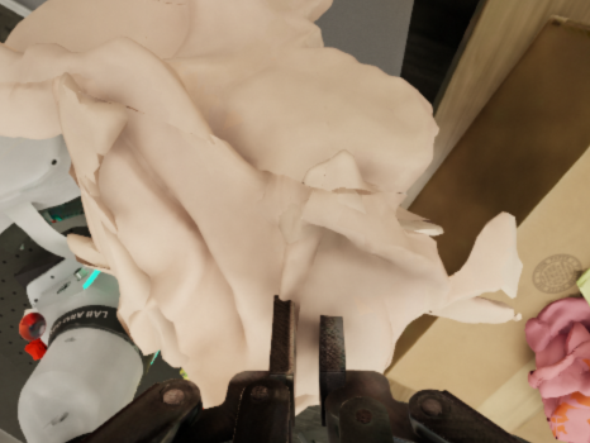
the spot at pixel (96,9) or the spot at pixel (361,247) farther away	spot at pixel (96,9)
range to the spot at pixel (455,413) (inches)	4
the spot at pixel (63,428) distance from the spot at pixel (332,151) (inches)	19
